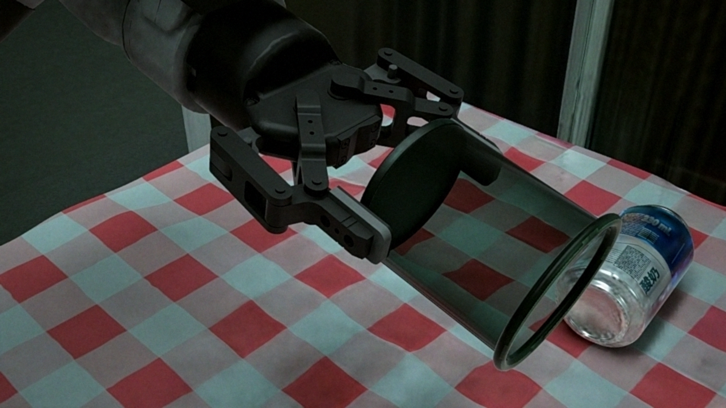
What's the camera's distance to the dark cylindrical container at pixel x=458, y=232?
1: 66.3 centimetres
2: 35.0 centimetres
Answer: 2
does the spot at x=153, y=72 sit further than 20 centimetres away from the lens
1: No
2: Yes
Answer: 2
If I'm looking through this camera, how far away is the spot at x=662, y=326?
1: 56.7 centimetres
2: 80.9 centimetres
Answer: 1
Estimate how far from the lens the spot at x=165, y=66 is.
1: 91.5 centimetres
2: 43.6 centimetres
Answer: 2
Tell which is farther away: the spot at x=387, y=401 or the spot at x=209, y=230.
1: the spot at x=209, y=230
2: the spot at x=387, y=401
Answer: 1
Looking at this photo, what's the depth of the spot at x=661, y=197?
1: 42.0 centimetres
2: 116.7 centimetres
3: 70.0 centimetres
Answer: 3
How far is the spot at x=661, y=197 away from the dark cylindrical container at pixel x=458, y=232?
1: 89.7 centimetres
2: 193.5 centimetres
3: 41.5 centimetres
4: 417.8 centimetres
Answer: 3
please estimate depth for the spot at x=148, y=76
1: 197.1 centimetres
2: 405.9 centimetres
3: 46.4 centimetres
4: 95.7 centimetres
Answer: 3
